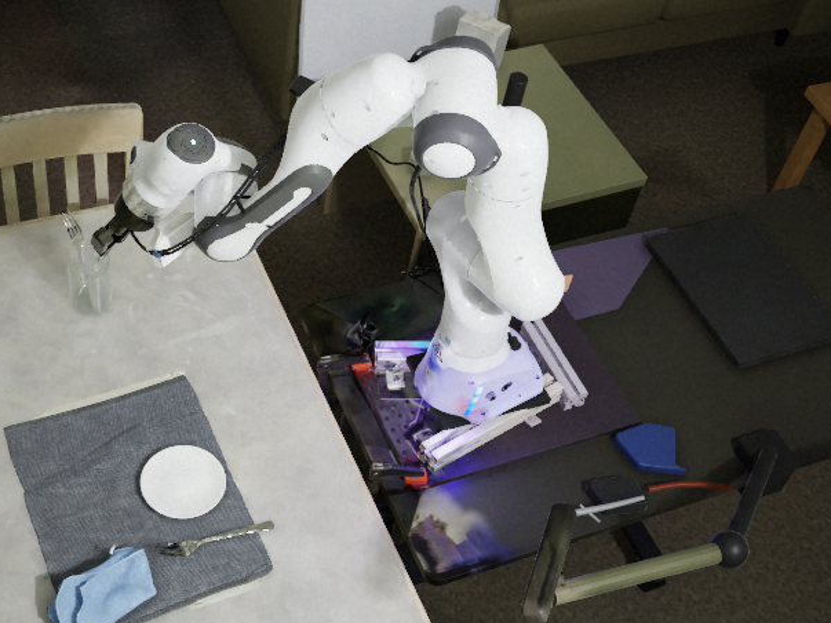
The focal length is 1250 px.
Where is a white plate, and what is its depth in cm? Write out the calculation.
Pixel: (190, 477)
Endpoints: (140, 481), (226, 481)
Span in the image = 226 − 140 = 86 px
Physical span ≈ 13.9 cm
Depth = focal length × physical span / span in the image = 1250 × 13.9 / 86 = 202.0 cm
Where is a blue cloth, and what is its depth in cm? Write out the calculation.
Pixel: (126, 569)
Endpoints: (86, 570), (119, 618)
Span in the image = √((119 − 86)² + (618 − 570)²) = 58 px
Physical span ≈ 8.7 cm
Depth = focal length × physical span / span in the image = 1250 × 8.7 / 58 = 187.5 cm
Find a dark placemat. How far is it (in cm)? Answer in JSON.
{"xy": [98, 462], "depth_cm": 206.5}
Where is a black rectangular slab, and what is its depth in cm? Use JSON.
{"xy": [722, 281], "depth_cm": 246.9}
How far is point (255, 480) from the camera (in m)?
2.072
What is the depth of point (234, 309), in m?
2.310
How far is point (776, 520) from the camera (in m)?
3.010
